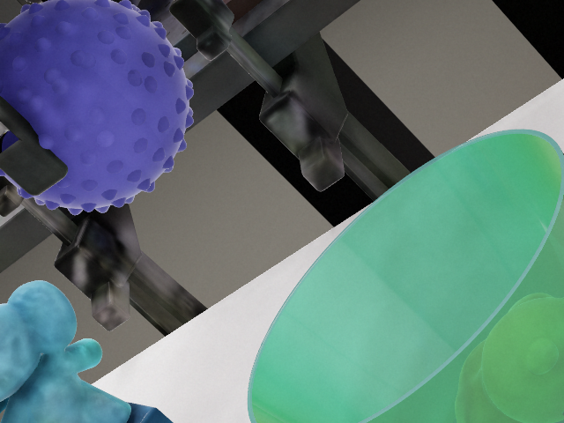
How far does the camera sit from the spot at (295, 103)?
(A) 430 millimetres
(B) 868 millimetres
B
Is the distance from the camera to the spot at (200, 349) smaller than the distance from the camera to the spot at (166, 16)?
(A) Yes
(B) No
A
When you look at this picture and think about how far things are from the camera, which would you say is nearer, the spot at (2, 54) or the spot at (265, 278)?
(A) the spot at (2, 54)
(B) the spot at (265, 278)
A
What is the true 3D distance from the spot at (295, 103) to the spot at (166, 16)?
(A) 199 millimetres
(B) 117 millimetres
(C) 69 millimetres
A
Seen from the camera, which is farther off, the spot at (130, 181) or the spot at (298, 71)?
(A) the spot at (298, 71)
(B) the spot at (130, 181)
A
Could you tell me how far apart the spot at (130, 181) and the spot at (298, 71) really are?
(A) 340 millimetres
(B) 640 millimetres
A
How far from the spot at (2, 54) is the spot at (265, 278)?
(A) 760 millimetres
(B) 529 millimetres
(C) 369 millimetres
C
